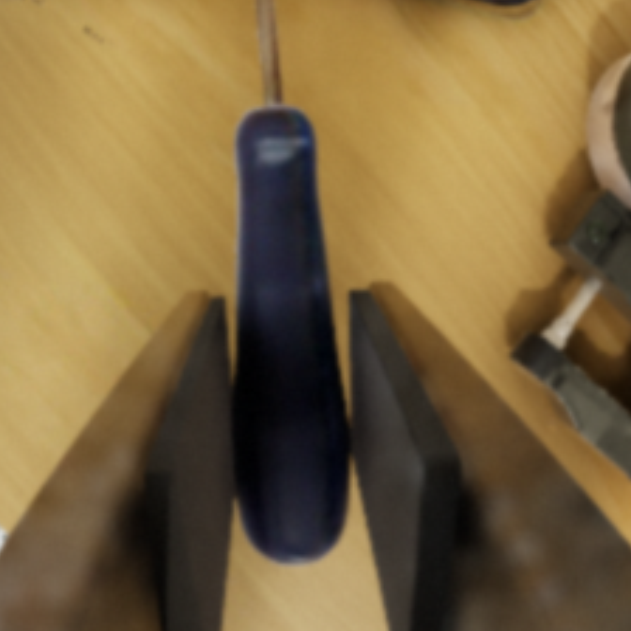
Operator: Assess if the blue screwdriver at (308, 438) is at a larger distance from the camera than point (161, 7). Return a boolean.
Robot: False
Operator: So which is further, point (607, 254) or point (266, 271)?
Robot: point (607, 254)
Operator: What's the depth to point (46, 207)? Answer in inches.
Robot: 5.6
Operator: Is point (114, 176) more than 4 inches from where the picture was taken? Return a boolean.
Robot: True
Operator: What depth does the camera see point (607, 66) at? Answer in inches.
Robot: 5.7
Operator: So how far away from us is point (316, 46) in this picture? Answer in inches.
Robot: 5.6
